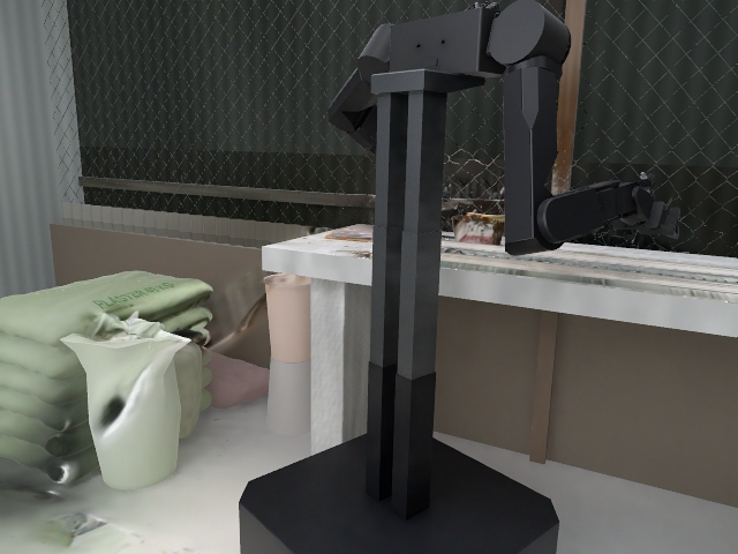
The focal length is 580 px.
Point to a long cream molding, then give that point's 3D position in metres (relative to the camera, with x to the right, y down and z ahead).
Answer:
(692, 284), at (0.701, 0.016, 1.246)

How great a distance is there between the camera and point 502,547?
1.260 m

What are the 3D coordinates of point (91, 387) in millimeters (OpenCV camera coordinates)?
(-865, 343, 1794)

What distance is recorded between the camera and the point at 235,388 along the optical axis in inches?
94.54

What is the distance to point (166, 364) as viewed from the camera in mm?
1790

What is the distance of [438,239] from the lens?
1241mm

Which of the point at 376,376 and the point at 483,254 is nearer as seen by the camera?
the point at 376,376

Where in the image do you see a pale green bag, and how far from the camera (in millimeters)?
(125,399), 1768 millimeters

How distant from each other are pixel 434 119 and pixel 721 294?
2.279ft

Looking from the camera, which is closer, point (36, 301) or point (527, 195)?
point (527, 195)

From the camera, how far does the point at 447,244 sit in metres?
1.698

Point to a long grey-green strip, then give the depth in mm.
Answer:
(592,279), 1300 mm

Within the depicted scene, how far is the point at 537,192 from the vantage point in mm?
1019

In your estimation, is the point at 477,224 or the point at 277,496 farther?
the point at 477,224

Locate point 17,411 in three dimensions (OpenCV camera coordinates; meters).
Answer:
(-1.147, 0.439, 1.880)

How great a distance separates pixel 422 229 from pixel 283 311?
1046 millimetres

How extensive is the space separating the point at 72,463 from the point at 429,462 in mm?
1218

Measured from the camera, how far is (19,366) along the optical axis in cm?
187.1

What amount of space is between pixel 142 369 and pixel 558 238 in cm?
132.2

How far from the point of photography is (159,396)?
1820 mm
